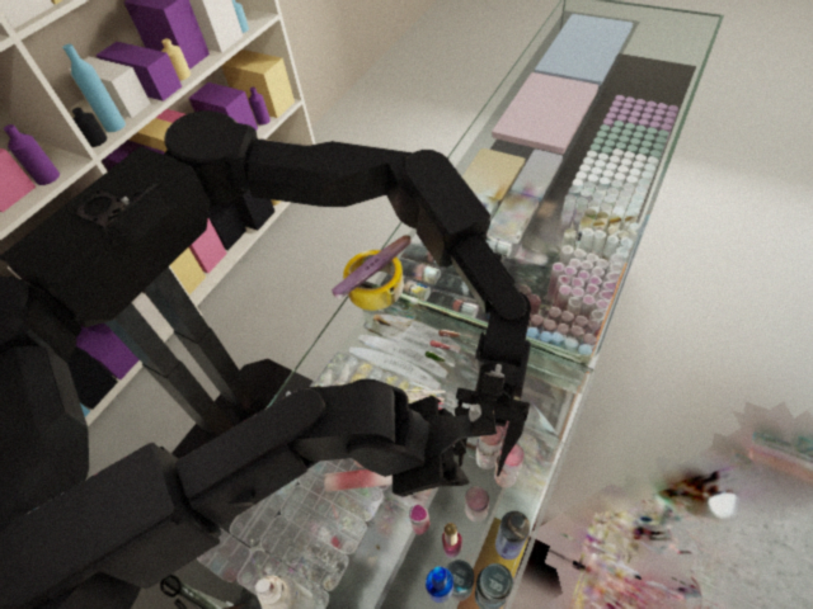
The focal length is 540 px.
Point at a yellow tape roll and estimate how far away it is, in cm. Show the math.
Position in the image: (388, 293)
Opposite edges: (359, 307), (402, 273)
Apparent size = √((402 − 359)² + (307 − 273)²) = 55 px
True size ≈ 9.8 cm
Depth = focal length × true size ÷ apparent size = 540 × 9.8 ÷ 55 = 96.2 cm
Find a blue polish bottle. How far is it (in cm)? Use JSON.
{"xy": [440, 596], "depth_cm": 65.1}
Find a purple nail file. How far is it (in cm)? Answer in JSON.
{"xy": [376, 261], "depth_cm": 96.0}
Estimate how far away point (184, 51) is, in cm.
194.2
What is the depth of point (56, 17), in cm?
146.8
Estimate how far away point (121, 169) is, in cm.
81.8
